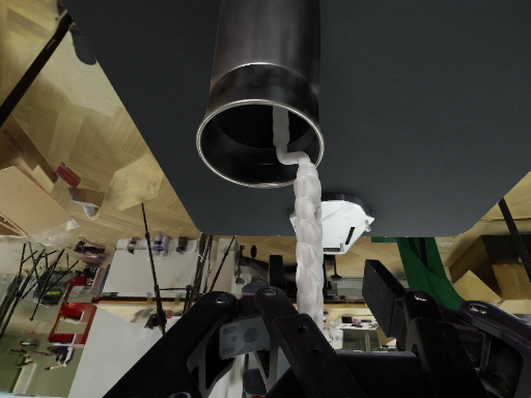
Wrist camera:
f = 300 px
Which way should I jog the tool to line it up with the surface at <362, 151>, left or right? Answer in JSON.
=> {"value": "right"}
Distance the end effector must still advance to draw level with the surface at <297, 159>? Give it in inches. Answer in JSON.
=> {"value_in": 2.2}
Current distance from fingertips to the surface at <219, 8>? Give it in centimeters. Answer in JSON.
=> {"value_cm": 32.1}
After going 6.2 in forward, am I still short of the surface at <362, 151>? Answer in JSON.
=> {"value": true}
